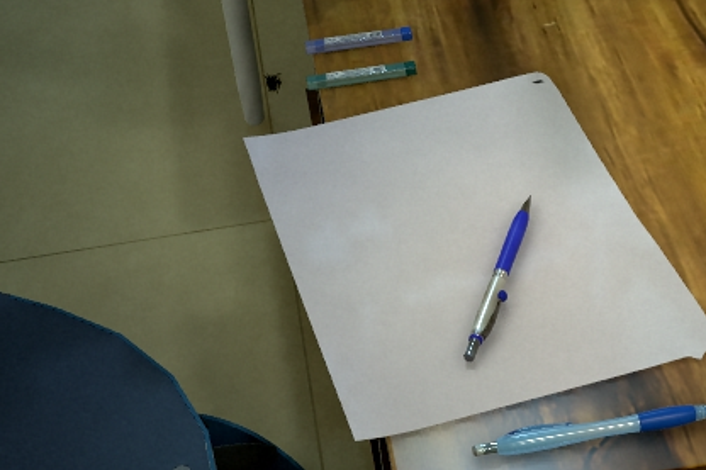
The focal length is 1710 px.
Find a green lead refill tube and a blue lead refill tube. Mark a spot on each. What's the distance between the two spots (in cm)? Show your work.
Green lead refill tube: at (357, 75), depth ~ 118.5 cm
Blue lead refill tube: at (374, 36), depth ~ 122.2 cm
Gap in the image plane ~ 3.2 cm
Depth gap = 122.2 - 118.5 = 3.7 cm
Distance = sqrt(gap in the image plane**2 + depth gap**2) = sqrt(3.2**2 + 3.7**2) = 4.9 cm
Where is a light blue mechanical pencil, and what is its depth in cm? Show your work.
Position in the image: (549, 435)
Edge pixels: (497, 444), (695, 410)
Span in pixels = sqrt((695 - 497)**2 + (444 - 410)**2) = 201 px
Real span ~ 10.8 cm
Distance = focal length * real span / span in pixels = 1710 * 10.8 / 201 = 91.9 cm
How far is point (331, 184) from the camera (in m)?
1.096
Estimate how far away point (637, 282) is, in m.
1.012
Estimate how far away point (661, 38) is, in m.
1.218
